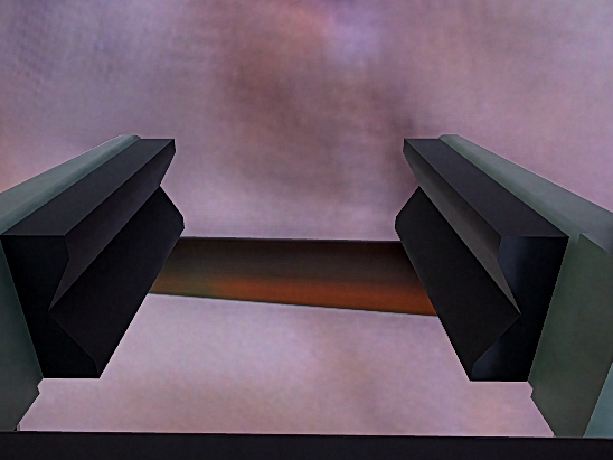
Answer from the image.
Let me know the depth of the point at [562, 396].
0.051 metres
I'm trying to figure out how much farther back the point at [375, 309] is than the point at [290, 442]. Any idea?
0.077 metres
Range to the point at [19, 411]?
0.052 metres
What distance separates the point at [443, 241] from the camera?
0.079 metres
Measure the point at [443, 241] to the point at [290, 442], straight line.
0.062 metres
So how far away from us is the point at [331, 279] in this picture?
0.100 metres
